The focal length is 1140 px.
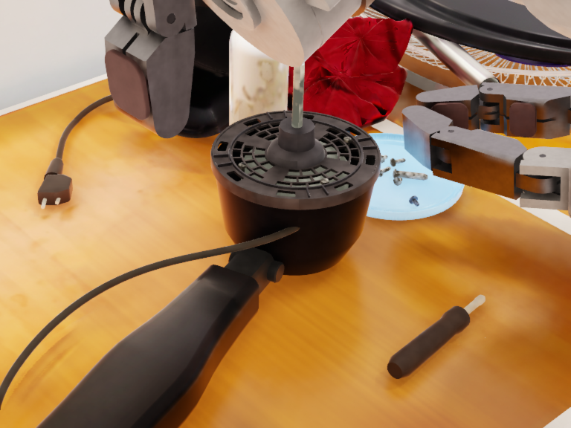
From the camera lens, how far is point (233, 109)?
37.83 inches

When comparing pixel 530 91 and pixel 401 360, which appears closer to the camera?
pixel 401 360

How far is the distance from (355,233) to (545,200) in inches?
5.58

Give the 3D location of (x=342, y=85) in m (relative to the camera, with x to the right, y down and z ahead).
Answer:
(0.053, -0.119, 1.058)

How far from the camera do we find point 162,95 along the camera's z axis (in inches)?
20.92

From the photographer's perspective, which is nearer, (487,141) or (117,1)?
(117,1)

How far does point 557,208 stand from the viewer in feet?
2.761

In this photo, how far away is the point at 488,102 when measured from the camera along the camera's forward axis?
948 mm

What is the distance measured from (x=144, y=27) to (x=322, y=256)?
0.361m

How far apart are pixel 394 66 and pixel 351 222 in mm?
270

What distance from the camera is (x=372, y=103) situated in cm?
107.0

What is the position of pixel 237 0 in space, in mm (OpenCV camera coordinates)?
(-17, -75, 400)

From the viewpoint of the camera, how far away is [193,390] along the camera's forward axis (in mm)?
734

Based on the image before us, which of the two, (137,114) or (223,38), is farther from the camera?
(223,38)

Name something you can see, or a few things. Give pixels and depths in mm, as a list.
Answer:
- black fan motor assembly (266,177): 830 mm
- black handled screwdriver (462,319): 819 mm
- black power plug (51,192): 938 mm
- white wire fan guard (565,72): 1045 mm

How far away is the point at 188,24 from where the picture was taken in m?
0.522

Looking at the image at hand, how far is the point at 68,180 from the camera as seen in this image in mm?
951

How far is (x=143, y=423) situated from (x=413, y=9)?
54.6cm
